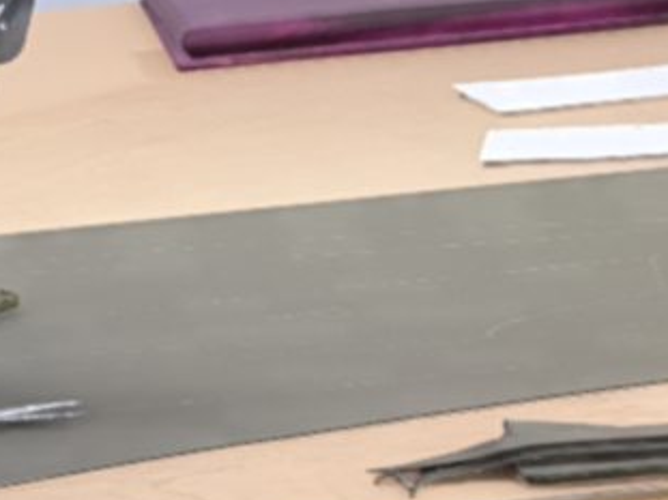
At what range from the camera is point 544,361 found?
383.8 centimetres

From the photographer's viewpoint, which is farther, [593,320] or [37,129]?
[37,129]

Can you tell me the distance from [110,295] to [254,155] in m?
0.48

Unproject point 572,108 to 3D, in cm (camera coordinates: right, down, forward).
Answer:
(20.4, -12.1, 468.1)

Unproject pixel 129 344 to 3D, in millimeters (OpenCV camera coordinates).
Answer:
(-147, 68, 3961)

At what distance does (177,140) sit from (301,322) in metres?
0.69

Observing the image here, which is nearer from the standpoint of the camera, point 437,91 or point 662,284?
point 662,284

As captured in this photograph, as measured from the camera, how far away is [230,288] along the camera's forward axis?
4109 mm

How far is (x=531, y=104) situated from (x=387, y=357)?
2.786 ft

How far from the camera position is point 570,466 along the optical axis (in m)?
3.54

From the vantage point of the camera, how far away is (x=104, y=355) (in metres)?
3.94

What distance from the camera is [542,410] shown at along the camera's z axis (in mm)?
3716

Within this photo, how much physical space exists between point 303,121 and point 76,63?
383 mm

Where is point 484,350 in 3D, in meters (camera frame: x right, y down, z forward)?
(0.106, 0.071, 3.878)

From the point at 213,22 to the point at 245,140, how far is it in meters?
0.36

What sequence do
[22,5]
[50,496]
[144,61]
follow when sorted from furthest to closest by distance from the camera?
[144,61] > [22,5] > [50,496]

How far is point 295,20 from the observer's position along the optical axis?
195.60 inches

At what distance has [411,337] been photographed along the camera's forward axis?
392.7 cm

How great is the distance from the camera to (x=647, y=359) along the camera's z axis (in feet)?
12.55

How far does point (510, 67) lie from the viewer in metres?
4.87

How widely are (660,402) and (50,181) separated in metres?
0.94

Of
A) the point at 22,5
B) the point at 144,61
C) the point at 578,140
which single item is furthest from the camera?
the point at 144,61

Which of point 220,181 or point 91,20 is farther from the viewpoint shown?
point 91,20
